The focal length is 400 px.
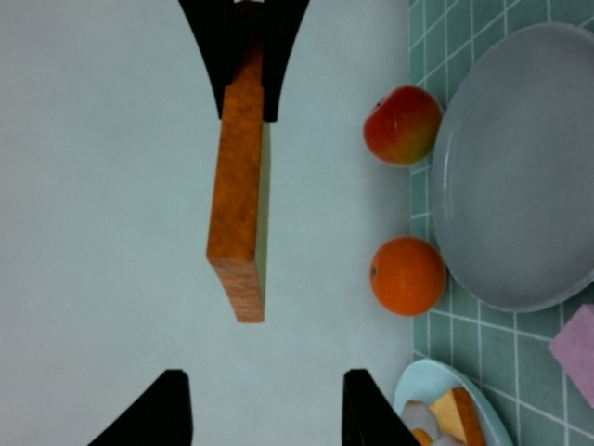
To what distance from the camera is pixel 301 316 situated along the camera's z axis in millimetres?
412

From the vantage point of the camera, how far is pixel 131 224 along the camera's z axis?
1.266 ft

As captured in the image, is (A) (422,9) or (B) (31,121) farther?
(A) (422,9)

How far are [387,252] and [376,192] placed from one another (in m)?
0.102

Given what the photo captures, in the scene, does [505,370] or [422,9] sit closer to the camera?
[505,370]

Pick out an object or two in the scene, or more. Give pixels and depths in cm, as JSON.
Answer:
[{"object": "orange fruit", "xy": [401, 265], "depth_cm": 34.2}, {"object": "bread slice", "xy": [244, 209], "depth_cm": 12.8}, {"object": "red fruit", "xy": [404, 109], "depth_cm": 34.5}]

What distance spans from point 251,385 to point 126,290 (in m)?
0.152

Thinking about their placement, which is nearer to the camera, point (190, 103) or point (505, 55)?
point (505, 55)

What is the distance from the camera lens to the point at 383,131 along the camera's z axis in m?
0.354

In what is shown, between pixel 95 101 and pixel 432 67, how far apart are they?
33.5 centimetres

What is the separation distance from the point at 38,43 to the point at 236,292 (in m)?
0.371

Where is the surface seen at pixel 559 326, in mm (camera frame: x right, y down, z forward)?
(162, 64, 248)

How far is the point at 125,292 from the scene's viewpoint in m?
0.380

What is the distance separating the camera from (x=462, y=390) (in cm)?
32.1

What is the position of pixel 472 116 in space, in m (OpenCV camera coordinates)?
(0.142, -0.086, 0.326)

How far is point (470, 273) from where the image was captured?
0.312 metres

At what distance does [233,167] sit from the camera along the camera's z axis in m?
0.135

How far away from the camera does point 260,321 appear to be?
0.722 ft
